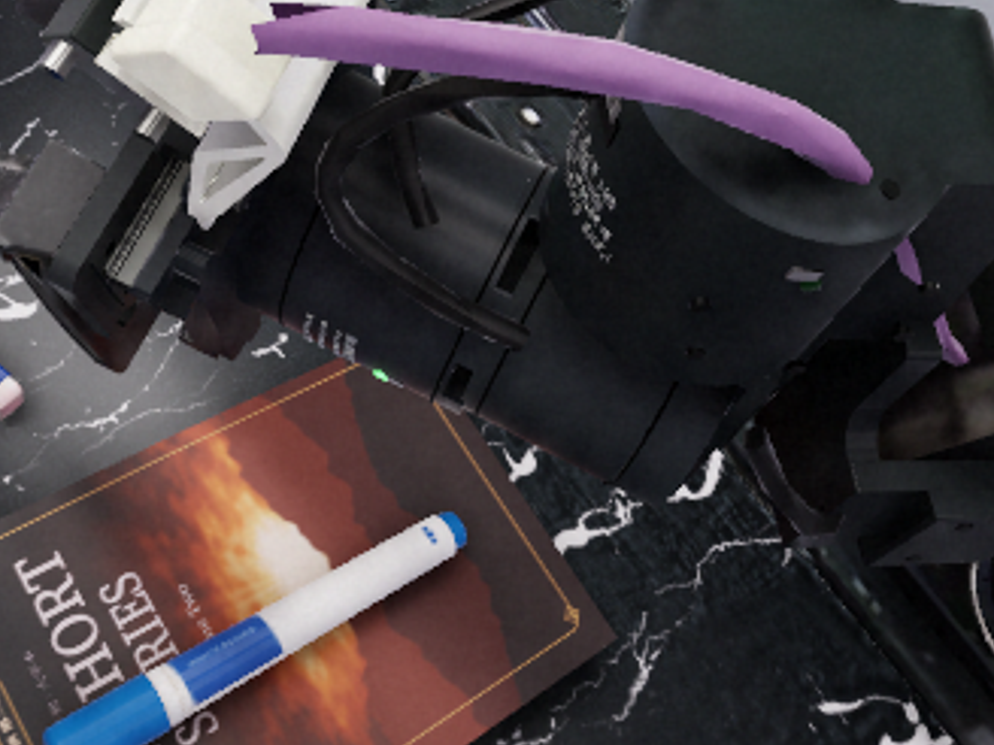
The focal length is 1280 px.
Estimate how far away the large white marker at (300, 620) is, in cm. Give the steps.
Actual size ≈ 11.2 cm
Endpoints: (160, 698), (466, 530)
Size in the image = √((466 − 160)² + (698 − 530)²) = 349 px
Distance from the camera = focal length × actual size / size in the image = 1280 × 11.2 / 349 = 41.1 cm
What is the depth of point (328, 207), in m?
0.236
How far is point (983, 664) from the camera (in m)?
0.489
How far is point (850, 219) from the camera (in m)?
0.189
